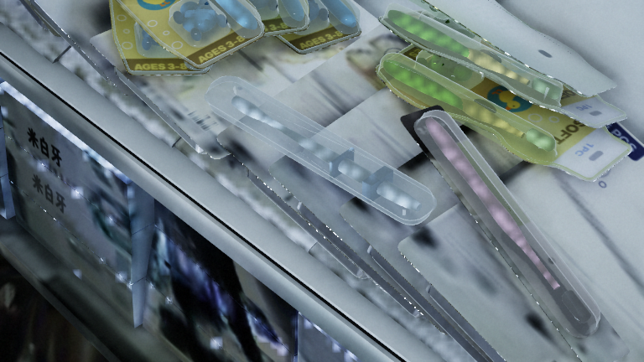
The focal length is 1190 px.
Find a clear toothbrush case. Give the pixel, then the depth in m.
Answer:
(339, 158), 0.838 m

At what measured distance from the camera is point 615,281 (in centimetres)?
82.4

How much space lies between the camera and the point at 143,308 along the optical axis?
124.7cm

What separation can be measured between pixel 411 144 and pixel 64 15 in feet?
1.162

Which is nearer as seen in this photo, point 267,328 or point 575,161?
point 575,161

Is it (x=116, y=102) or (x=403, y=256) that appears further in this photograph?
(x=116, y=102)

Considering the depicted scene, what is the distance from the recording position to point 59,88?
108.5 centimetres

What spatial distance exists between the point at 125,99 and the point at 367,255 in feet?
1.082

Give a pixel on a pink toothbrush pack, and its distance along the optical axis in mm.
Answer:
(477, 182), 827 mm

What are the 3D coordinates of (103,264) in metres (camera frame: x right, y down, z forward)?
(-0.228, 0.087, 1.247)

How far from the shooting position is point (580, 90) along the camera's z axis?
0.876 m

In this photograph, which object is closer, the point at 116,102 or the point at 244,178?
the point at 244,178

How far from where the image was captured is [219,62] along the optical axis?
103.0 cm

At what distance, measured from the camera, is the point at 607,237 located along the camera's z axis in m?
0.847

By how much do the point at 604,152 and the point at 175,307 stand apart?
500mm

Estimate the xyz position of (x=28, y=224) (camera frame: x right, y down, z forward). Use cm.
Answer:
(-33.4, 5.0, 135.8)

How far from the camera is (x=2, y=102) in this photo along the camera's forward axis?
50.06 inches

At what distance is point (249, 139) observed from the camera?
2.967ft

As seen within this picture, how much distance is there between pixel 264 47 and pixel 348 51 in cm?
9.9
